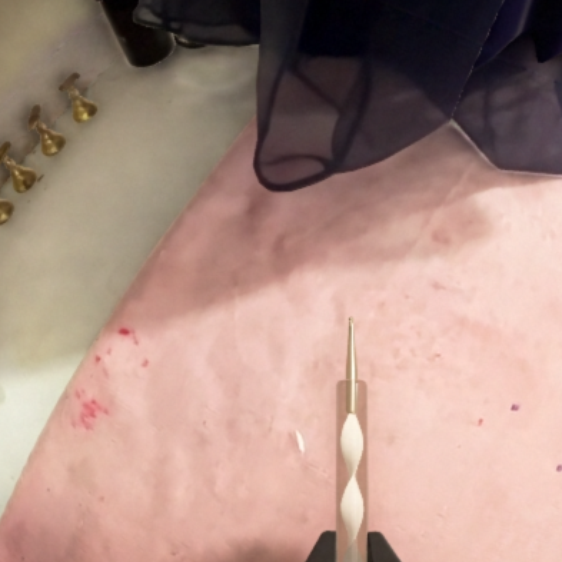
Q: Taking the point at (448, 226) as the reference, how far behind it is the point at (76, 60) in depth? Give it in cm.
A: 4.9
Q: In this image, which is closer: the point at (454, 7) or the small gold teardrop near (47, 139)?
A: point at (454, 7)
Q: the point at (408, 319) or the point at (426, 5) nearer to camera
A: point at (426, 5)
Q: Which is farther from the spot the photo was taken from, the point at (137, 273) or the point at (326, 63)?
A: point at (137, 273)
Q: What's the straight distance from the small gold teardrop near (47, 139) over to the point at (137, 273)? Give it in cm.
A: 9.9
